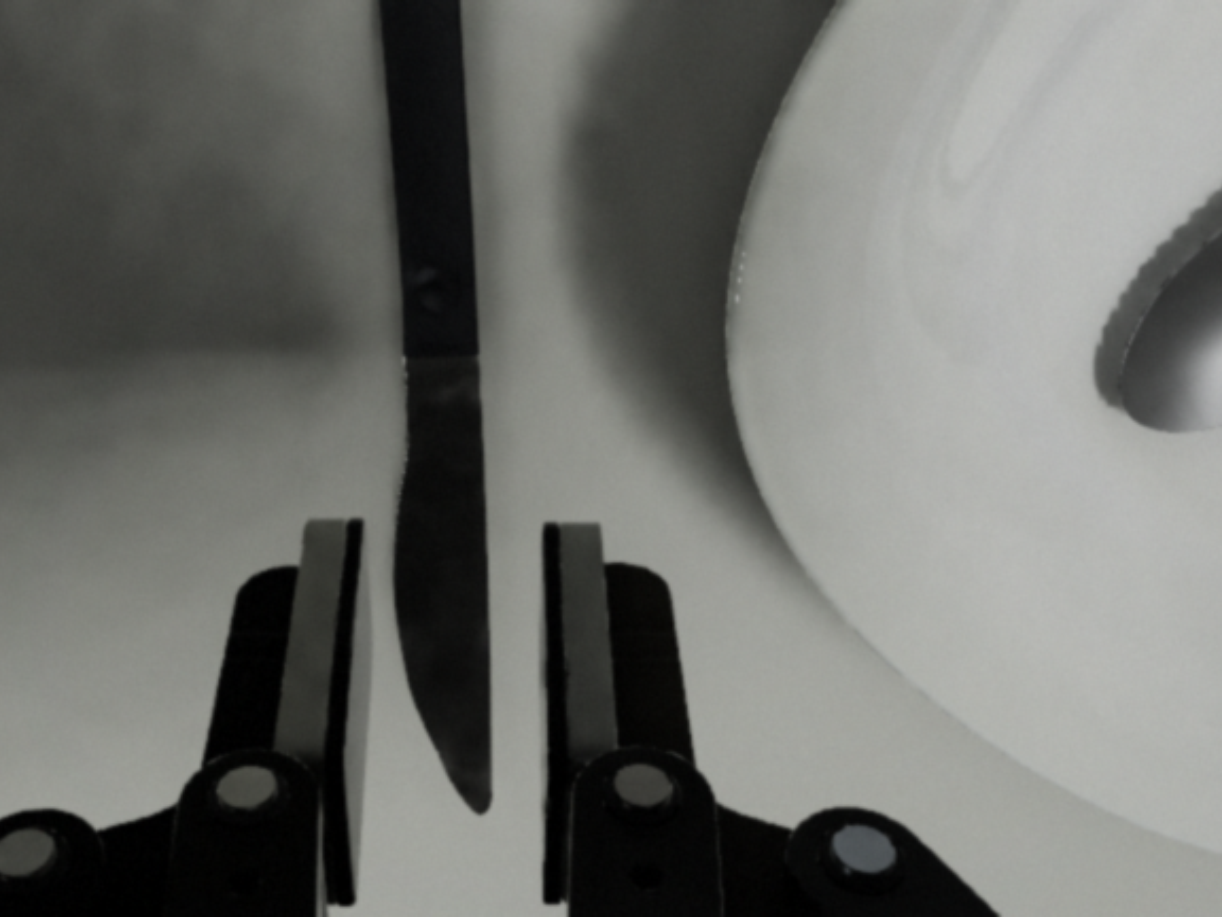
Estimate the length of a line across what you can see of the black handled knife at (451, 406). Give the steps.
Actual span ≈ 1.2 cm
Opposite edges: (405, 408), (481, 406)
Apparent span = √((481 - 405)² + (408 - 406)²) = 76 px
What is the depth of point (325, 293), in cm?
21.9
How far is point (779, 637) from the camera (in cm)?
26.1
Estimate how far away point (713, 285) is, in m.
0.218
